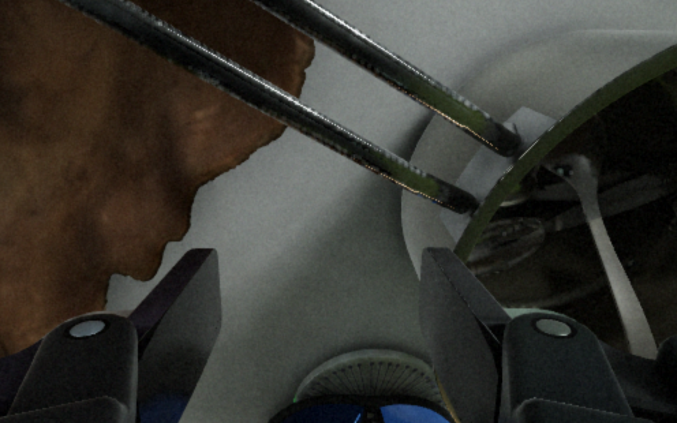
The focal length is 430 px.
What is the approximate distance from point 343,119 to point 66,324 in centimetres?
17.0

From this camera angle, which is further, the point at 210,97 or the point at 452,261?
the point at 210,97

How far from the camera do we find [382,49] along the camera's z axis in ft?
0.33

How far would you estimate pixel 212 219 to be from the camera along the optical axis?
0.23 m

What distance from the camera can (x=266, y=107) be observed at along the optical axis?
0.10 m

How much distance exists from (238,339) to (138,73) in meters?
0.16

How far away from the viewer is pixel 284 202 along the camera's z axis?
0.745ft

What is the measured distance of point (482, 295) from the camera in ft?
0.25

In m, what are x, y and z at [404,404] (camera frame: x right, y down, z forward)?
(0.041, 0.122, 0.267)

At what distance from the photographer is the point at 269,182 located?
0.728ft

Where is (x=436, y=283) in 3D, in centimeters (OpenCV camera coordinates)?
(2.0, 1.5, 9.0)

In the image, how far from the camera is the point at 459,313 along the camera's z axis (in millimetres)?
75

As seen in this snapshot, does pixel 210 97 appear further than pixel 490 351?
Yes

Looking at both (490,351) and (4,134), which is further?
(4,134)

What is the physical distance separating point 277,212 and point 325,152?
0.04 m

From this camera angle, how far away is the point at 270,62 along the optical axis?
0.525 ft

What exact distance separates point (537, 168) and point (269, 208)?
135 mm

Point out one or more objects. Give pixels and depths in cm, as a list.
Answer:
- metal spoon [569, 157]: 18.5 cm
- sunglasses [309, 420]: 26.2 cm
